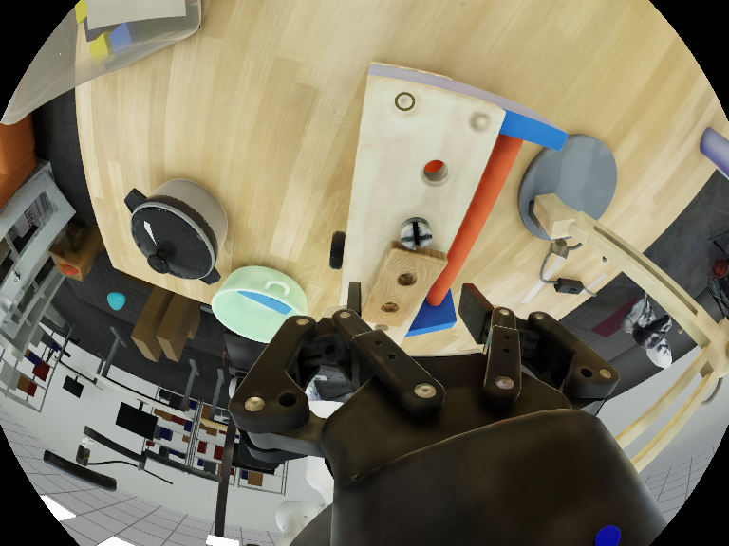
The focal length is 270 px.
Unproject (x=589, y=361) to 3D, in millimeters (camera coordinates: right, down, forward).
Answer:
(90, 35, 78)

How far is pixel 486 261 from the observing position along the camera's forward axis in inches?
13.91

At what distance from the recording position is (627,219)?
270 mm

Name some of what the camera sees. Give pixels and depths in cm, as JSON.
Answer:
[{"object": "desk lamp", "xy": [552, 178], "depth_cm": 23.8}, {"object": "toy bolt", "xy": [409, 229], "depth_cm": 15.4}, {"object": "lamp cord", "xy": [569, 285], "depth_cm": 36.1}, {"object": "pot lid", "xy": [160, 226], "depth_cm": 22.9}]

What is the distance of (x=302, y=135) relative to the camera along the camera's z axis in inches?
9.17

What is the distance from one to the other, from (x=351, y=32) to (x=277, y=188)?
0.585 ft

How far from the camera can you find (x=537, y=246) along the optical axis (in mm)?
327

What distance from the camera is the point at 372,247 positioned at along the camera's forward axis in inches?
7.05

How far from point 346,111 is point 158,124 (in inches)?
8.33

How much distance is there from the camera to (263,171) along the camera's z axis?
0.262m

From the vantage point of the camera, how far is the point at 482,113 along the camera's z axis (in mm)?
107

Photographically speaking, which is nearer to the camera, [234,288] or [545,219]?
[545,219]

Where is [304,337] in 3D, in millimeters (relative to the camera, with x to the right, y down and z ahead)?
(-24, 26, 105)

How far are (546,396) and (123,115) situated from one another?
42.2cm

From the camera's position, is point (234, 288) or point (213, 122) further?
point (234, 288)

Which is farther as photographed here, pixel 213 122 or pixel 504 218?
pixel 504 218

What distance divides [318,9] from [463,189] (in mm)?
189

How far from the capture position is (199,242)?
0.833ft
